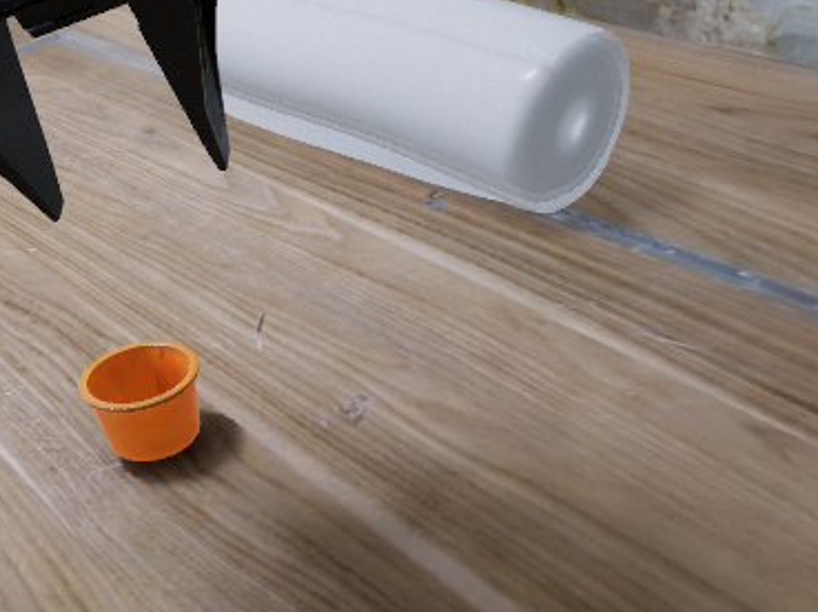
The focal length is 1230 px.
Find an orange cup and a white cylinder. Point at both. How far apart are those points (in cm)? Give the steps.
Orange cup: at (136, 398), depth ≈ 65.2 cm
White cylinder: at (282, 49), depth ≈ 86.6 cm
Difference in the image plane ≈ 27.4 cm
Depth difference = 86.6 - 65.2 = 21.4 cm
Distance = sqrt(difference in the image plane^2 + depth difference^2) = sqrt(27.4^2 + 21.4^2) = 34.8 cm
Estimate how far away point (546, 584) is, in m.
0.503
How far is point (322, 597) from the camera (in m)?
0.521
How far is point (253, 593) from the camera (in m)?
0.531
